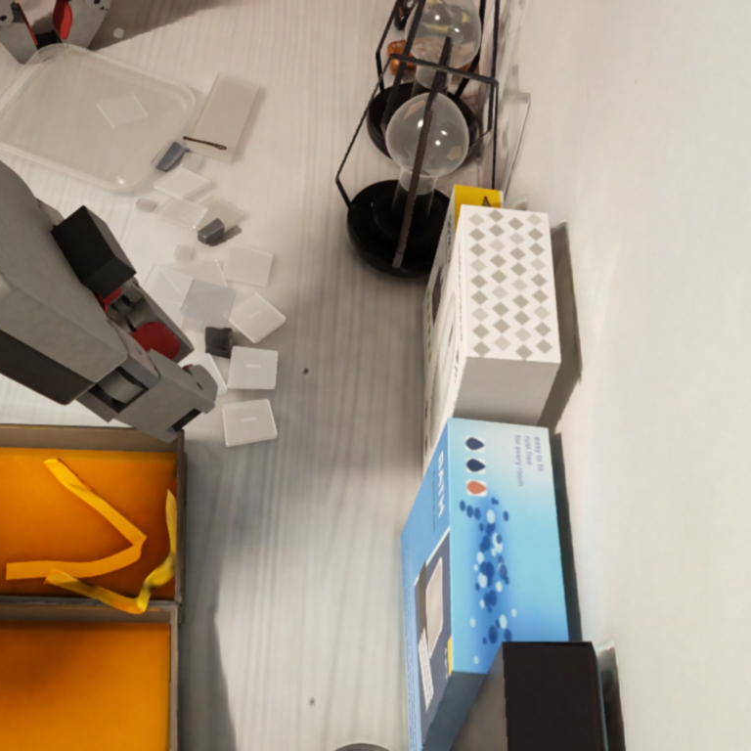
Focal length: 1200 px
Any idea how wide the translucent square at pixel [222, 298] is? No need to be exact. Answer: 0.03 metres.
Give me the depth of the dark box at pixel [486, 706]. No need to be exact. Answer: 0.59 metres.
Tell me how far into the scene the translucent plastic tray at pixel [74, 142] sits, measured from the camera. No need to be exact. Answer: 0.97 metres.
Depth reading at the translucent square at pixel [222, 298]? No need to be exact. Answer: 0.89 metres.
